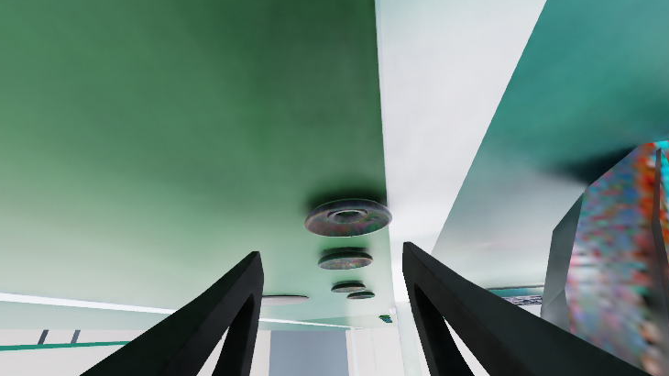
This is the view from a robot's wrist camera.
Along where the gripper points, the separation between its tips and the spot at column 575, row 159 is 0.2 in.
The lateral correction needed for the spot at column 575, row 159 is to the right.
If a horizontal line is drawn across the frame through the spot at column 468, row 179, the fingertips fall below it.
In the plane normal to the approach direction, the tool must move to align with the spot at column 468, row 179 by 2.2 in right and 1.1 in up.
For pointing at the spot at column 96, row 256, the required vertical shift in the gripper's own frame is down.
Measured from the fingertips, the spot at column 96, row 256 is 6.3 in away.
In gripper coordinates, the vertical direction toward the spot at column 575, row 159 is up.
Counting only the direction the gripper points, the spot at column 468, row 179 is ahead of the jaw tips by 0.4 in.
